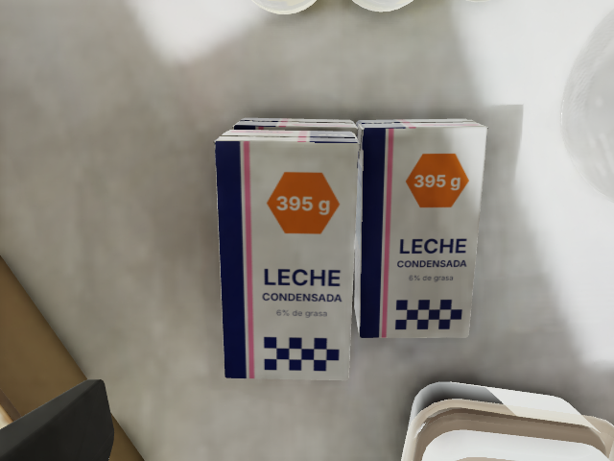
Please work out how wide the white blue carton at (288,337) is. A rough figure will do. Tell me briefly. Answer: The width across the white blue carton at (288,337) works out to 6 centimetres.
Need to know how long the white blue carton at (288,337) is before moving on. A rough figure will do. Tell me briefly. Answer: The maximum extent of the white blue carton at (288,337) is roughly 12 centimetres.
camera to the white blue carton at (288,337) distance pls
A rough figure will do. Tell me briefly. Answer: The white blue carton at (288,337) is at a depth of 24 centimetres.
